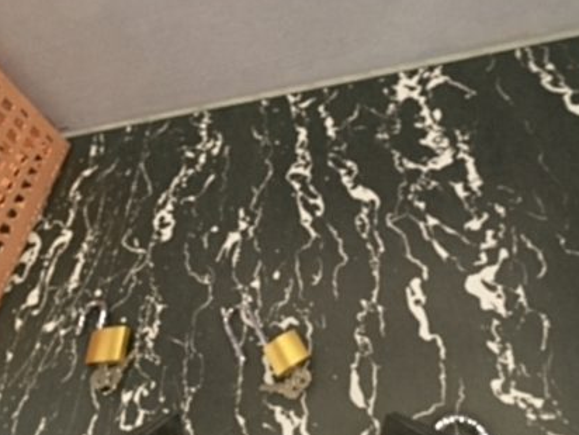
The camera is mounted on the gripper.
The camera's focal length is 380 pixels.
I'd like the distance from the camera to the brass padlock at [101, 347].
0.322 metres
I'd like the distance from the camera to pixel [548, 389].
0.253 metres
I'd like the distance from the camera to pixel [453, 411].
0.255 metres
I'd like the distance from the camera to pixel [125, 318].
0.351 metres
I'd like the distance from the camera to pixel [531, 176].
0.353 metres
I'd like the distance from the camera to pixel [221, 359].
0.309 metres
